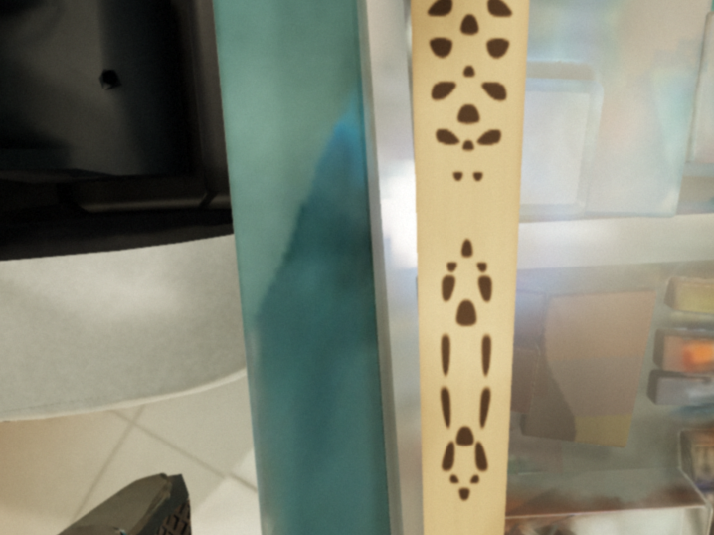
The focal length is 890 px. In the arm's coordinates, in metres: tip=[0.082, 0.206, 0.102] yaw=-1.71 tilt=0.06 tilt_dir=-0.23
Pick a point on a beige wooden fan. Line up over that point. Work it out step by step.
Beige wooden fan: at (483, 67)
Spot straight below the gripper: (457, 456)
Gap right in the image ≈ 0.005 m
Gap up in the image ≈ 0.071 m
Image right, in the arm's axes = (cos(yaw), sin(yaw)) = (cos(-1.71), sin(-1.71)) = (-0.139, -0.990)
Image up, in the arm's axes = (-sin(yaw), cos(yaw)) = (0.990, -0.139)
Move = gap right * image right + gap up * image up = 0.005 * (-0.139, -0.990) + 0.071 * (0.990, -0.139) = (0.070, -0.015) m
Target = tip + move = (0.082, 0.206) + (0.070, -0.015) = (0.152, 0.191) m
Length of the move = sqrt(0.070^2 + (-0.015)^2) = 0.072 m
Lined up before moving (within 0.02 m)? 0.072 >= 0.02, so no
